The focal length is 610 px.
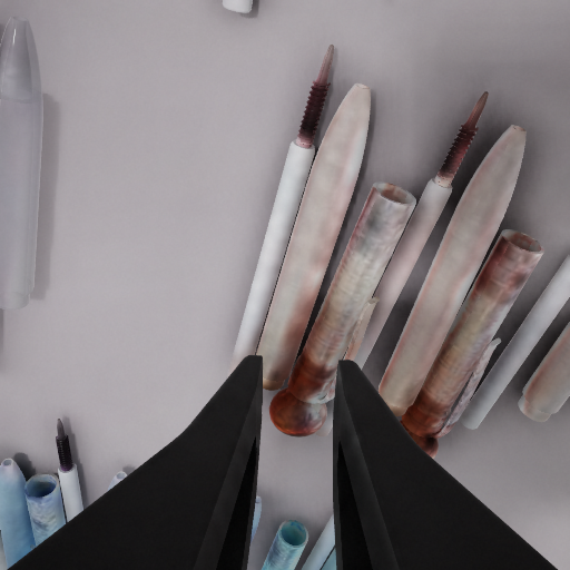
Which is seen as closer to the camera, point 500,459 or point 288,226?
point 288,226

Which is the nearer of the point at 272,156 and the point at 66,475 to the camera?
the point at 272,156

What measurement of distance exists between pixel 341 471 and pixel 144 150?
0.088 meters

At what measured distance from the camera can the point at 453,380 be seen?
0.167m

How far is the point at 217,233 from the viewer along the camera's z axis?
15.7 centimetres

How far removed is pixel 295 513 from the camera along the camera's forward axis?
0.219m

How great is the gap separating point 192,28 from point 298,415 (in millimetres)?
105

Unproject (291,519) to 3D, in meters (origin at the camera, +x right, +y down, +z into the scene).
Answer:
(0.002, 0.085, 0.221)

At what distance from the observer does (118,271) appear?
164 millimetres

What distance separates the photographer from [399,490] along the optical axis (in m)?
0.067

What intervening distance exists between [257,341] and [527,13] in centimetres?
10.2

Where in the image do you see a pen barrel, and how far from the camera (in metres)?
[473,204], 0.140 metres

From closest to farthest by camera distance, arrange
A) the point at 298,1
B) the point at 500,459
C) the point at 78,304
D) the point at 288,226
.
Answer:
the point at 298,1
the point at 288,226
the point at 78,304
the point at 500,459

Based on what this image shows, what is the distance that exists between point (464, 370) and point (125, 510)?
0.122 meters

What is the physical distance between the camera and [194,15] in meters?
0.128

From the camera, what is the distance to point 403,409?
0.175 m

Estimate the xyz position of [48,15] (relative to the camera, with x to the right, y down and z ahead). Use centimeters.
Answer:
(-5.0, -5.7, 12.9)

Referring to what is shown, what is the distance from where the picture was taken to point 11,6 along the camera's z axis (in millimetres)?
128

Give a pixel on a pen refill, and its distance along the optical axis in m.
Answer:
[248,328], 0.166 m
